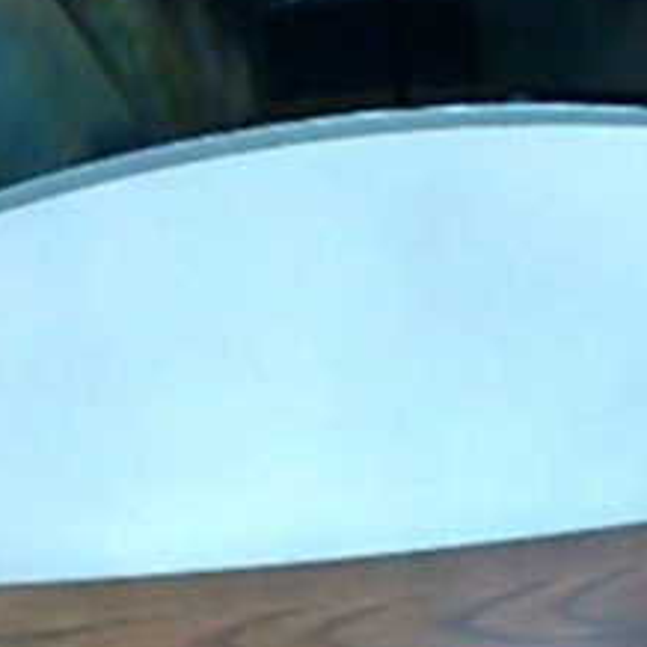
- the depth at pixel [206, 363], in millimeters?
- Around 498 millimeters.
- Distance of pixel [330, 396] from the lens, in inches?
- Around 19.9 inches.
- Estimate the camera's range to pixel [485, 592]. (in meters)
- Around 0.475 meters.
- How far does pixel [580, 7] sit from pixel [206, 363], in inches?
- Around 16.8 inches.
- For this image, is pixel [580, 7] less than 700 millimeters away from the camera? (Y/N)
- Y.
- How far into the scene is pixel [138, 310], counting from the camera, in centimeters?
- Around 48.7 centimeters.
